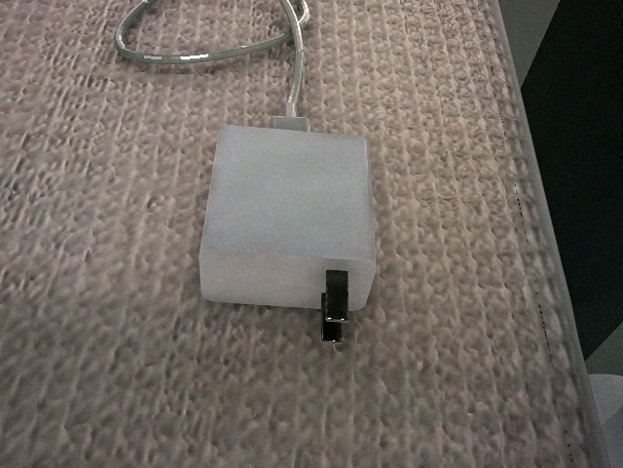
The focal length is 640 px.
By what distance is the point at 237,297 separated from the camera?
19.1 centimetres

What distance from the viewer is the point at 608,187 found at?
1.602 feet

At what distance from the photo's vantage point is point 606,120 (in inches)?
17.19

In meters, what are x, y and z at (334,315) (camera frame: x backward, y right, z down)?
(-0.170, 0.006, 0.022)

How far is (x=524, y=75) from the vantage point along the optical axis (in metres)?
1.531

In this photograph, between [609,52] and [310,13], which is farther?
[609,52]

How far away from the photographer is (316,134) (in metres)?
0.204

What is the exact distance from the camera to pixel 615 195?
49.5cm

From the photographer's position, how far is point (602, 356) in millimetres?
1072

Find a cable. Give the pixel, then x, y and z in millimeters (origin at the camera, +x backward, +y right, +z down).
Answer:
[302, 23], at (-277, -4, -91)

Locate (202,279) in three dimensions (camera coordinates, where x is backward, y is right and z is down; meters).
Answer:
(-0.184, -0.031, 0.013)

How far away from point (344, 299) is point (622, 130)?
35.1 centimetres

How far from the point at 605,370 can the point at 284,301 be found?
101.5 centimetres

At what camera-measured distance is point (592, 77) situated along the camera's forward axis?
45.2 cm

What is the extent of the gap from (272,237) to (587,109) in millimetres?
357

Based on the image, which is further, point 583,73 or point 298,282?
point 583,73

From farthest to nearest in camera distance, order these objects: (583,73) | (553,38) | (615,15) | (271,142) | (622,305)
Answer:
(622,305) > (553,38) > (583,73) > (615,15) > (271,142)

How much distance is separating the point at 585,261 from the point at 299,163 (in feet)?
1.457

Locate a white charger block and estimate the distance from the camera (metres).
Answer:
[294,252], 0.175 metres
